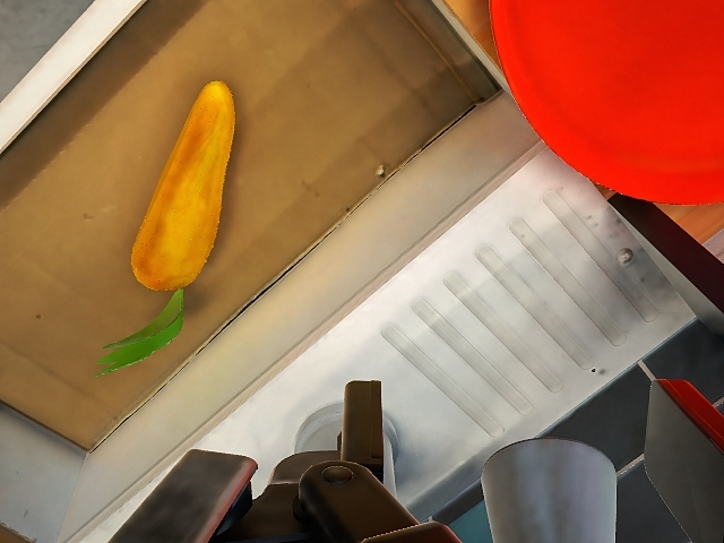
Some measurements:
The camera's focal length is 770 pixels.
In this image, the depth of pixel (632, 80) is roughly 11.9 in.
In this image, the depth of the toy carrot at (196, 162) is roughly 14.3 in.
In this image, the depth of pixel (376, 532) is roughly 4.0 in.
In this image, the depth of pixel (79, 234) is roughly 15.8 in.
